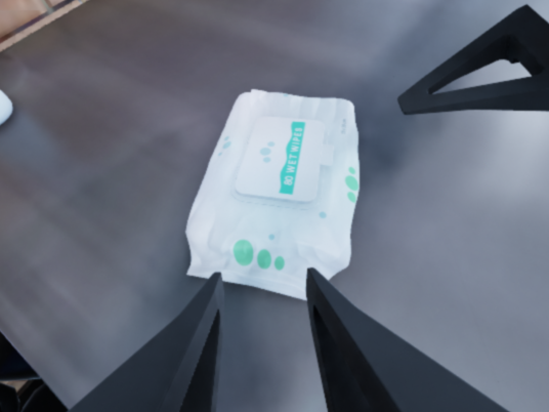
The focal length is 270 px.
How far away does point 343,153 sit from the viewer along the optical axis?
0.724 feet

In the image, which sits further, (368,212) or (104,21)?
(104,21)

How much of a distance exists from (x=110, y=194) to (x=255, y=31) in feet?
1.012

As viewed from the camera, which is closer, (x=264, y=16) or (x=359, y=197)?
(x=359, y=197)

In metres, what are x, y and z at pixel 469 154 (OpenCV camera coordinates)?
(0.191, -0.050, 0.278)

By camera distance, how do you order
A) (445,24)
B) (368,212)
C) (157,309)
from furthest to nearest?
(445,24)
(368,212)
(157,309)

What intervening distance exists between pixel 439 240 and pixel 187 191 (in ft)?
0.757

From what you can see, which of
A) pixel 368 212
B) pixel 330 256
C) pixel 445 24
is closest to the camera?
pixel 330 256

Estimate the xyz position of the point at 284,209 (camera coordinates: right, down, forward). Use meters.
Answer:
(0.006, 0.003, 0.188)

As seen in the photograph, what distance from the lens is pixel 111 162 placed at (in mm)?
277

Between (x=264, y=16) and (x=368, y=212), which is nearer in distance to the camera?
(x=368, y=212)

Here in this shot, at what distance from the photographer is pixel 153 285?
8.34 inches

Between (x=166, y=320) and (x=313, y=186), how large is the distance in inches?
6.03

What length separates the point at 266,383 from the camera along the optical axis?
17.8cm

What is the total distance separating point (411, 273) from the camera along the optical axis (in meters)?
0.218

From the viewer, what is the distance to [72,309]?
20.2cm

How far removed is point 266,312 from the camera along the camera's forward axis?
0.202m

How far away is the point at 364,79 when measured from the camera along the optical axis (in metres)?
0.337

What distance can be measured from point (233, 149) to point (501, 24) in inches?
7.18

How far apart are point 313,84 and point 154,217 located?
0.243 m

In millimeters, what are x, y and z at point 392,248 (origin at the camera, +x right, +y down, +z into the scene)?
(98, 36, 228)

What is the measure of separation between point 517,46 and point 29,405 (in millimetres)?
785

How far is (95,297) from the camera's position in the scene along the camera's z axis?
207 millimetres
